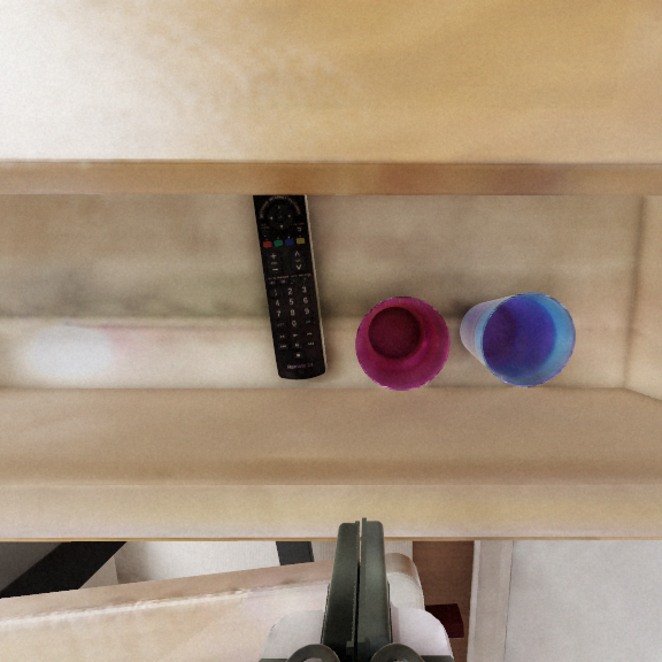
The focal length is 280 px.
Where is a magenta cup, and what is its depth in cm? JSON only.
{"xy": [386, 333], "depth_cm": 30.1}
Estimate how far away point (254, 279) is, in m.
0.297
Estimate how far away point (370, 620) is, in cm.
6.1
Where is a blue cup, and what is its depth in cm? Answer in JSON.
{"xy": [508, 329], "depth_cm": 30.0}
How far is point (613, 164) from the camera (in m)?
0.073
